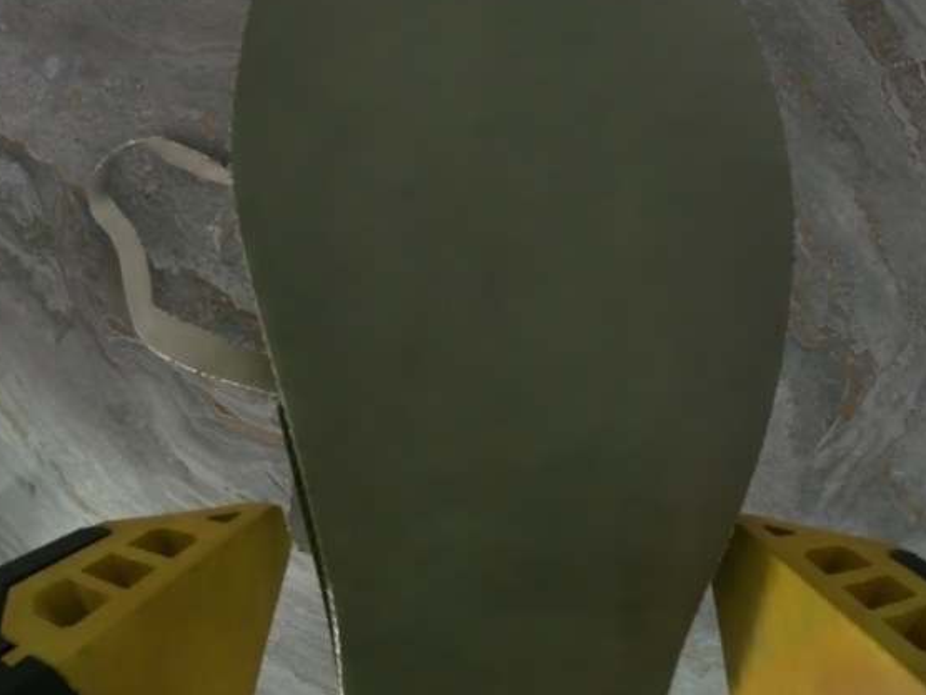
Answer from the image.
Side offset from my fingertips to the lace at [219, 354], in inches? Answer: 2.4 to the left
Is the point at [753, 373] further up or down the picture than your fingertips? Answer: up
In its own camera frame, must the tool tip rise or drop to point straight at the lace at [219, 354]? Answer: up
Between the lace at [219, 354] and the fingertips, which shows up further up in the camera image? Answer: the lace at [219, 354]
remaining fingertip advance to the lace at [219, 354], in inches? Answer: 0.5
